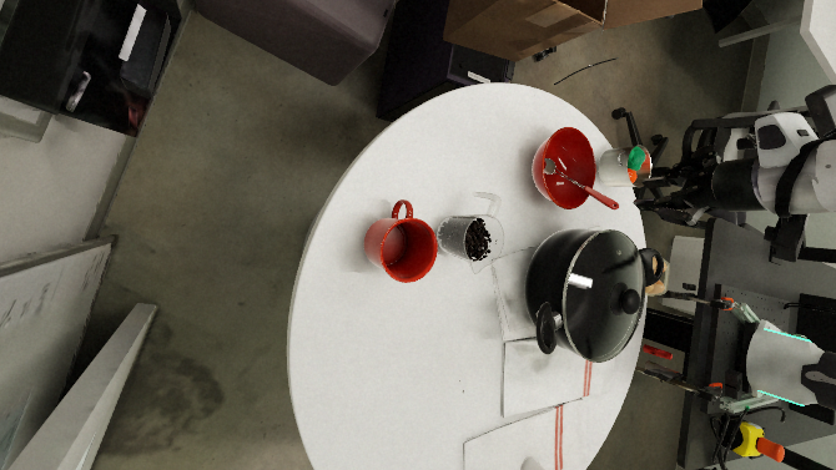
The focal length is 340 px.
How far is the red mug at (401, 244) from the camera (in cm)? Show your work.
Actual size ~ 10.9 cm
Opposite edges: (379, 219), (427, 273)
Size in pixels = sqrt((427 - 379)**2 + (273 - 219)**2) = 72 px
Depth = focal length * actual size / size in pixels = 340 * 10.9 / 72 = 51.5 cm
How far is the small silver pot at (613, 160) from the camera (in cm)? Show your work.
Actual size ~ 11.5 cm
Opposite edges: (599, 166), (651, 166)
Size in pixels = 651 - 599 = 52 px
Depth = focal length * actual size / size in pixels = 340 * 11.5 / 52 = 75.2 cm
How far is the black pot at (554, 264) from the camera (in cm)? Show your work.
Actual size ~ 23.6 cm
Opposite edges: (546, 354), (567, 229)
Size in pixels = sqrt((567 - 546)**2 + (354 - 229)**2) = 127 px
Depth = focal length * actual size / size in pixels = 340 * 23.6 / 127 = 63.2 cm
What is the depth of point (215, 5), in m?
0.94
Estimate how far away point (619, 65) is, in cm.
196.8
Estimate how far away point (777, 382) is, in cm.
78.4
